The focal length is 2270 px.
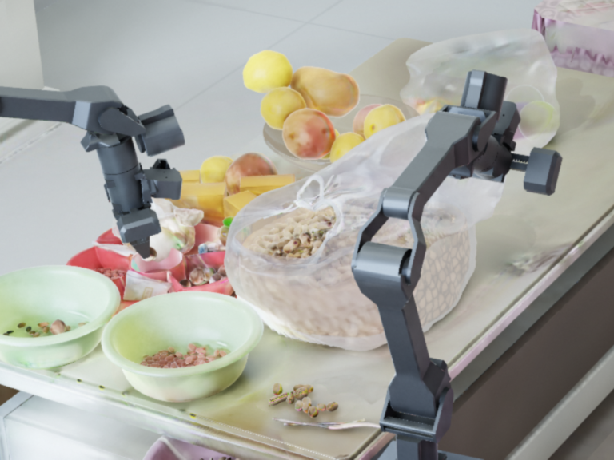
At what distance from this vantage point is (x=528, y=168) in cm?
317.8

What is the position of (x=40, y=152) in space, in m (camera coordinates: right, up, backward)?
(-0.607, 0.177, -5.180)

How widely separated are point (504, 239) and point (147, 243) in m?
0.62

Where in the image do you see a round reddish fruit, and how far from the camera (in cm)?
(305, 124), 382.2 cm

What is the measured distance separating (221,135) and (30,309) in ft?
5.47

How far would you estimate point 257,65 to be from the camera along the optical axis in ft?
12.87

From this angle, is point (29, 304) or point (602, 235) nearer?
point (29, 304)

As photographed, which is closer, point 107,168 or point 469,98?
point 469,98

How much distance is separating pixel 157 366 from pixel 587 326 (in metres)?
0.84

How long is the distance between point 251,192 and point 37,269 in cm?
39.2

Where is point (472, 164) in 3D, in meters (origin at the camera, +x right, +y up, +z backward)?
(0.225, 0.089, -3.091)

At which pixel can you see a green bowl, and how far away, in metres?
[71, 307], 3.583 metres

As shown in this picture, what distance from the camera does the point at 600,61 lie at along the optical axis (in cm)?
468.1

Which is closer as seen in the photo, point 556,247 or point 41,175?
point 556,247

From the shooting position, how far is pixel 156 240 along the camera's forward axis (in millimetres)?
3663

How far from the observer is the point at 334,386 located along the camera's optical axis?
3.36 m

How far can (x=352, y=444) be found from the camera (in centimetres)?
322.1

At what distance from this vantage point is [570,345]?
3.83 m

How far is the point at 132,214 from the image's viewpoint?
3425 mm
